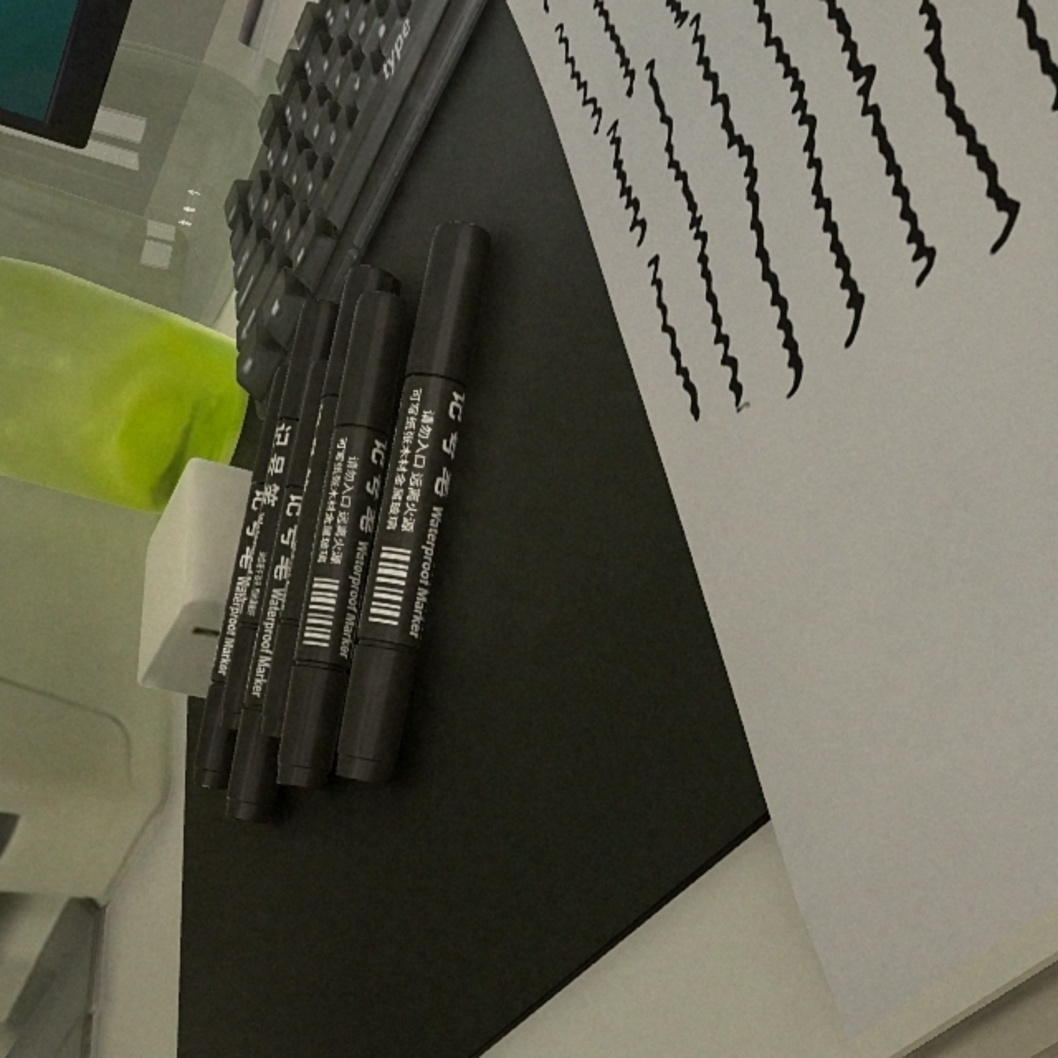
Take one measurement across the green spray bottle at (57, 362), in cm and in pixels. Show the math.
True size ≈ 8.0 cm
Edge pixels: (19, 479), (85, 281)
Apparent size = sqrt((85 - 19)^2 + (479 - 281)^2) = 209 px
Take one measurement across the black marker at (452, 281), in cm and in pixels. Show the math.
True size ≈ 3.9 cm
Edge pixels: (437, 375), (463, 221)
Apparent size = sqrt((463 - 437)^2 + (375 - 221)^2) = 156 px
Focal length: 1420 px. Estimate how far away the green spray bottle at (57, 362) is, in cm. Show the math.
Depth = focal length * true size / apparent size = 1420 * 8.0 / 209 = 54.4 cm
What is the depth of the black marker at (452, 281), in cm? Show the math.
Depth = focal length * true size / apparent size = 1420 * 3.9 / 156 = 35.5 cm
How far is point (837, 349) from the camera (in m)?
0.215
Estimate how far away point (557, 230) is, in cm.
31.9
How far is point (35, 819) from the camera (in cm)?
52.1
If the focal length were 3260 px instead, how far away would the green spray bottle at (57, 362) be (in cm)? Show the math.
Depth = focal length * true size / apparent size = 3260 * 8.0 / 209 = 124.8 cm
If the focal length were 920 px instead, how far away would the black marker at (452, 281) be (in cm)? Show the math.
Depth = focal length * true size / apparent size = 920 * 3.9 / 156 = 23.0 cm
